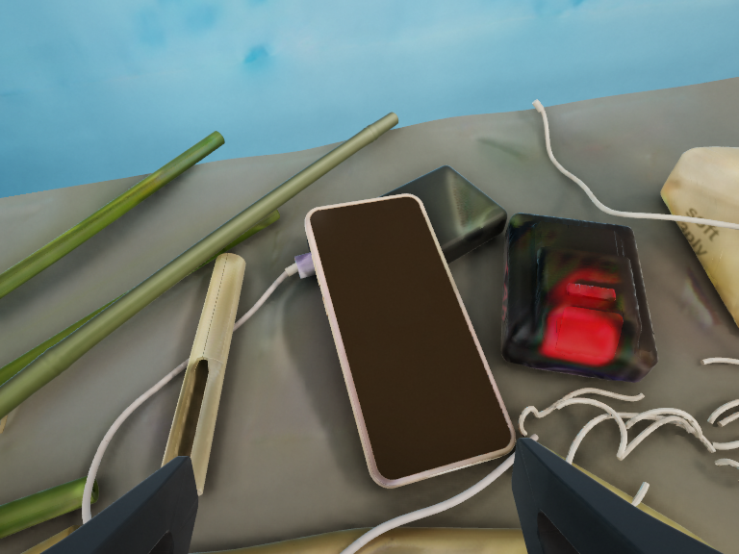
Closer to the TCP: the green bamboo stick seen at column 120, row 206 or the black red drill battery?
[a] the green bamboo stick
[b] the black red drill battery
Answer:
b
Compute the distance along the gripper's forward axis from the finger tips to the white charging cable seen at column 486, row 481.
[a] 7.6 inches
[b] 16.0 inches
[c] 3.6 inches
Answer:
c
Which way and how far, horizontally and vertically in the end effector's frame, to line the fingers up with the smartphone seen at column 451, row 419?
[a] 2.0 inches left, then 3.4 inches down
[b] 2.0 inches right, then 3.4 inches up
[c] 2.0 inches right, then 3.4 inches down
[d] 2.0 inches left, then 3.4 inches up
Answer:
c
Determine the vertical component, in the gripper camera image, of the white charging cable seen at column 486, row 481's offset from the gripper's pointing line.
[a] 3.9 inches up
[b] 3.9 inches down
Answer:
b
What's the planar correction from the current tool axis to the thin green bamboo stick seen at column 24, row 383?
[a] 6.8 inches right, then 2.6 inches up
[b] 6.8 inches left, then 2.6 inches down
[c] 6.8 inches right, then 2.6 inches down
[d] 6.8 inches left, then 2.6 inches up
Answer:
b
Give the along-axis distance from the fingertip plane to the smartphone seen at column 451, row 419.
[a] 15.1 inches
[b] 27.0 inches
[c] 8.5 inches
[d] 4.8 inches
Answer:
d
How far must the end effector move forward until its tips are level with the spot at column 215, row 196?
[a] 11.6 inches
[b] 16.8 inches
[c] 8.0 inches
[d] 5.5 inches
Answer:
a
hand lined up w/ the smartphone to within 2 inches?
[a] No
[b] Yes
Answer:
a
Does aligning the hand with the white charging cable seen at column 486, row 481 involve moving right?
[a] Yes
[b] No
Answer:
a
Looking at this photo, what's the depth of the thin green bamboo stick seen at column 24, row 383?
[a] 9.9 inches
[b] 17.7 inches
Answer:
a
